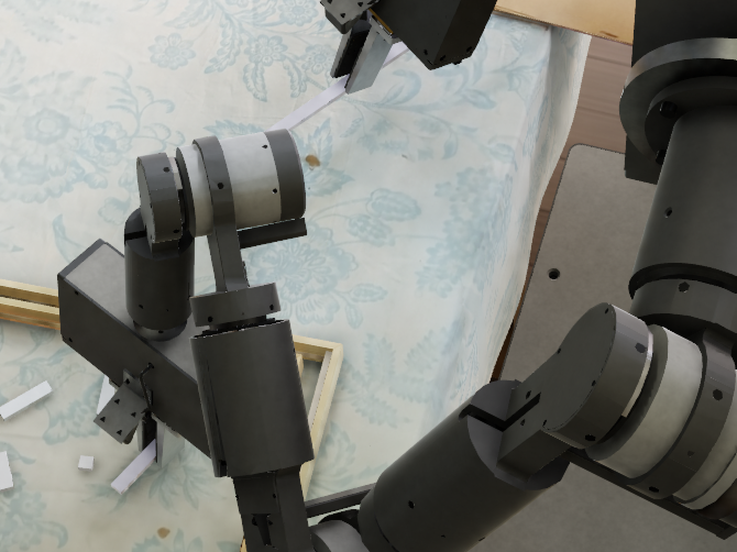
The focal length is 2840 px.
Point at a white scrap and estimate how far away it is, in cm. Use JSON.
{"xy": [28, 401], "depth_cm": 212.2}
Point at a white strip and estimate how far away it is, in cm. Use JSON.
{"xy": [146, 456], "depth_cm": 207.2}
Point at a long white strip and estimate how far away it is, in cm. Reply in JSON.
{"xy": [320, 99], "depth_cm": 216.1}
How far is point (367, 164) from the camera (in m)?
2.215
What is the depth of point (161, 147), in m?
2.234
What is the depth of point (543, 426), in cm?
165.6
